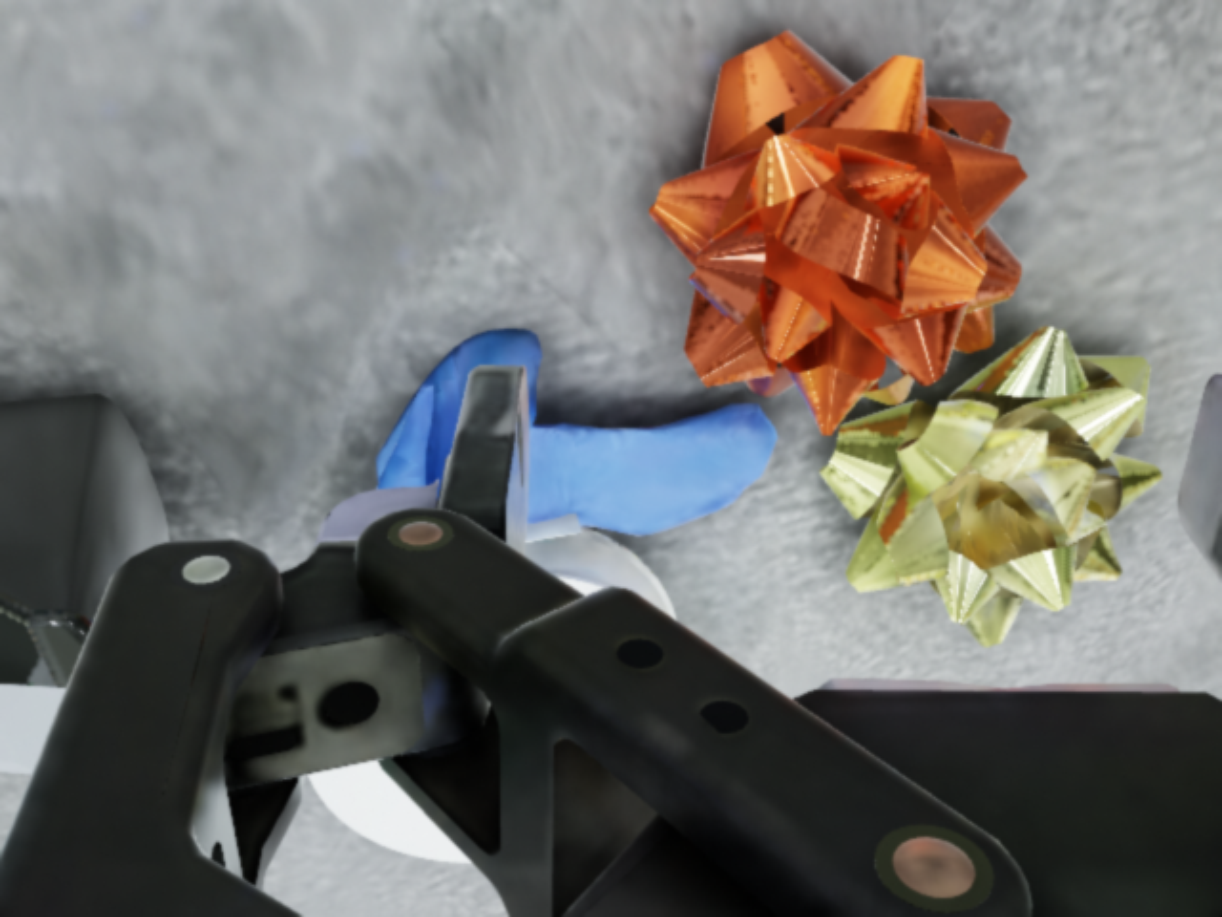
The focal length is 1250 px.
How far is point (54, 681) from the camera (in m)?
0.174
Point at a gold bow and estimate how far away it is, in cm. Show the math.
Position in the image: (1016, 436)
Endpoints: (846, 571), (1143, 425)
Span in pixels = √((1143 - 846)² + (571 - 425)²) = 331 px
Physical span ≈ 6.7 cm
Distance from the camera = focal length · physical span / span in pixels = 1250 · 6.7 / 331 = 25.3 cm
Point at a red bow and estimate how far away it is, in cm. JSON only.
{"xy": [785, 235], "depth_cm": 20.4}
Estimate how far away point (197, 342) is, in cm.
22.2
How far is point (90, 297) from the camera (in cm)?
21.3
